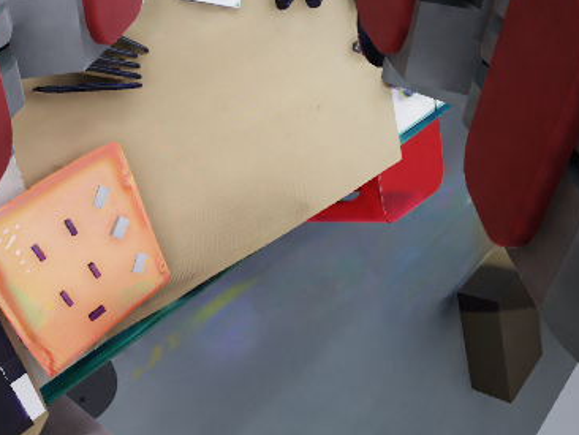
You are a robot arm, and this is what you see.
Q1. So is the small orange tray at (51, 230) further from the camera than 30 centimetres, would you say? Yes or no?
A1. yes

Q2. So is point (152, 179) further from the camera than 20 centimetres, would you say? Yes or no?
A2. yes

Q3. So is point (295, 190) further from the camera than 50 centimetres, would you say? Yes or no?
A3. yes

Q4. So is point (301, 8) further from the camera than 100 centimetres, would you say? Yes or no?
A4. no

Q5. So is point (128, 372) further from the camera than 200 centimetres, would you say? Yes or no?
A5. no

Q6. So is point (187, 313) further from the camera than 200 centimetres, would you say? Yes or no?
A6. no

